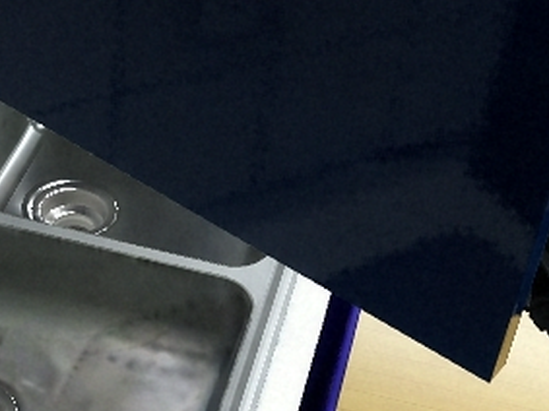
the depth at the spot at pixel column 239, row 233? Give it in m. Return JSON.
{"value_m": 0.814}
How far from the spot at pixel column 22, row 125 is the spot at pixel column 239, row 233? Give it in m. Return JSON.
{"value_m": 1.203}
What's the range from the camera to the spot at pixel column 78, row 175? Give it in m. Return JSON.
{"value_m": 1.931}
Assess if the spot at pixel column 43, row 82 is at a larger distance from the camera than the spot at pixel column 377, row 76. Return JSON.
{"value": true}
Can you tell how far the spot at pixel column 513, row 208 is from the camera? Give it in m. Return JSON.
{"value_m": 0.682}
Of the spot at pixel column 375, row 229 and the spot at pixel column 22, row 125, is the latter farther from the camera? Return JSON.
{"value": true}
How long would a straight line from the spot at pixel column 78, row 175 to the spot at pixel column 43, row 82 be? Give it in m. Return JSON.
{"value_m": 1.085}
